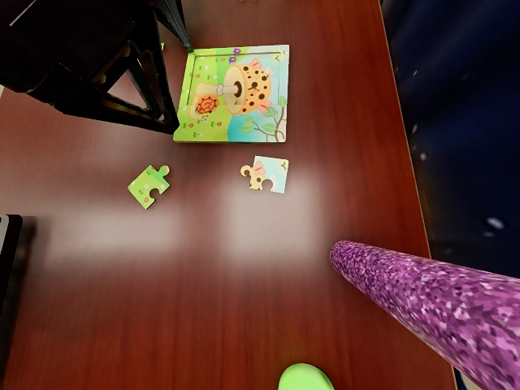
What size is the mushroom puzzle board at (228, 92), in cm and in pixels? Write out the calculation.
Actual size ≈ 14.4 cm
Opposite edges: (181, 92), (287, 94)
Size in the image = √((287 - 181)² + (94 - 92)²) = 106 px
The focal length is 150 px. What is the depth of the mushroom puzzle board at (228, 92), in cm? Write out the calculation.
Depth = focal length × actual size / size in the image = 150 × 14.4 / 106 = 20.4 cm
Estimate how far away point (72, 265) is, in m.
0.184
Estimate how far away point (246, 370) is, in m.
0.149
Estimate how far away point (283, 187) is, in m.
0.175
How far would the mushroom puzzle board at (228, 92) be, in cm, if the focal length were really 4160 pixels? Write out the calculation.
Depth = focal length × actual size / size in the image = 4160 × 14.4 / 106 = 565.1 cm
